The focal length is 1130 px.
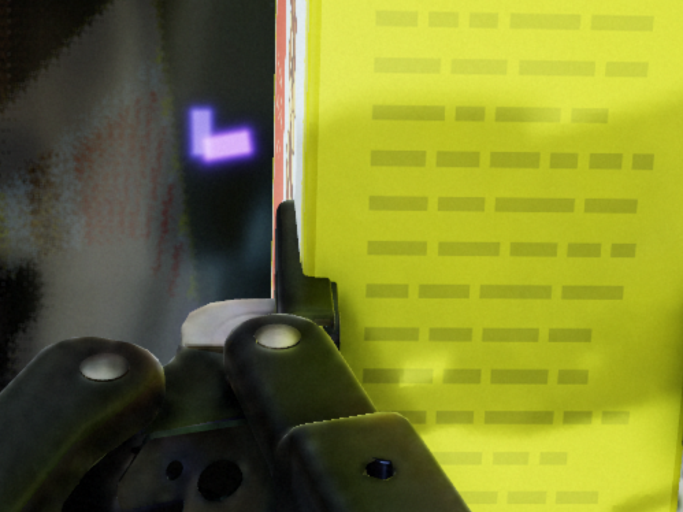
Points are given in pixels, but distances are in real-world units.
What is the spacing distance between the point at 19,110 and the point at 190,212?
52mm

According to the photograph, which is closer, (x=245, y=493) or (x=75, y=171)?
(x=245, y=493)

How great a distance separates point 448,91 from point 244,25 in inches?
7.29

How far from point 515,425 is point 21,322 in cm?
17.3

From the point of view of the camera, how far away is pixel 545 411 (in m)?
0.146

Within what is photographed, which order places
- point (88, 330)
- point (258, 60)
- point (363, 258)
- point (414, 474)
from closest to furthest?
1. point (414, 474)
2. point (363, 258)
3. point (88, 330)
4. point (258, 60)

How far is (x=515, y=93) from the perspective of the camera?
0.448 feet

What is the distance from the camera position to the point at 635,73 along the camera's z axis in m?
0.137

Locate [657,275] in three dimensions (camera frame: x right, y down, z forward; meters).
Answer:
(0.040, 0.002, 0.143)

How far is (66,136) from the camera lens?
0.955 ft

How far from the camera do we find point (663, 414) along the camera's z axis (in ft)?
0.485

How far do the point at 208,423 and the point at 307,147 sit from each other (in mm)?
37

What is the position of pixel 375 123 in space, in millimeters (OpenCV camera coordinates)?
(4, -16, 136)

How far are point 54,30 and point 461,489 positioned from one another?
7.51 inches

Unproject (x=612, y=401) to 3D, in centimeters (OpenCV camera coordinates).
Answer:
(3.5, 1.9, 14.7)

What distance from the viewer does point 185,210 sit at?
0.303 m

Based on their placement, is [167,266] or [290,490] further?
[167,266]

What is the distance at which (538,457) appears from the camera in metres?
0.148

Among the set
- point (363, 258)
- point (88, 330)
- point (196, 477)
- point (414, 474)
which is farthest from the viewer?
point (88, 330)

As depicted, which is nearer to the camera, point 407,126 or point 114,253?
point 407,126

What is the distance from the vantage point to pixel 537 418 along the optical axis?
0.147m

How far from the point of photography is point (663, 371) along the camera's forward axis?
0.147 m

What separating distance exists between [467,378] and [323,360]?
33mm
